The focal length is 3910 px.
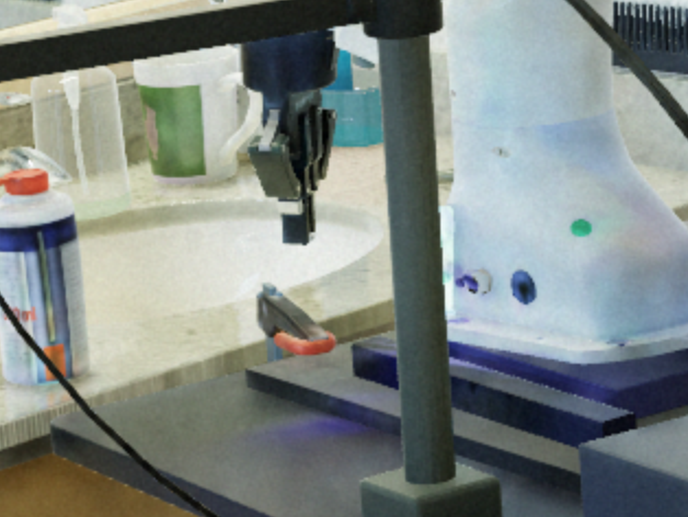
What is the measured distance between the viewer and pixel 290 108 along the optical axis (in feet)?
9.839

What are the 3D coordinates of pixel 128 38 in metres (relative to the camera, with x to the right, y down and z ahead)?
(-0.122, -0.125, 2.212)

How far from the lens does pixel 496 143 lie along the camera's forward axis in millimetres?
2600

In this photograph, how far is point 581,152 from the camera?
2600 millimetres

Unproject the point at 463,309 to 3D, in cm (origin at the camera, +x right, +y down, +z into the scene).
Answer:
(8.0, 3.5, 263.9)

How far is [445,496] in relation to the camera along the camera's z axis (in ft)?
7.630

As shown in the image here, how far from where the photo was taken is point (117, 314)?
10.881 feet

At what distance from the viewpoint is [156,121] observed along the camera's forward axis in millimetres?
3358

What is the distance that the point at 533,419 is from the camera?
2.518 metres

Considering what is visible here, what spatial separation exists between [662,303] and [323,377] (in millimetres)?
267

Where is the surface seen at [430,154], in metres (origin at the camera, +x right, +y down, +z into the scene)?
(0.051, -0.061, 2.303)

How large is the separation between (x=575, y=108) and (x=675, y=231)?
10.5 cm

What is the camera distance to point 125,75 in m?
3.455

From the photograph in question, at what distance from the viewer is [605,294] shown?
8.352 ft
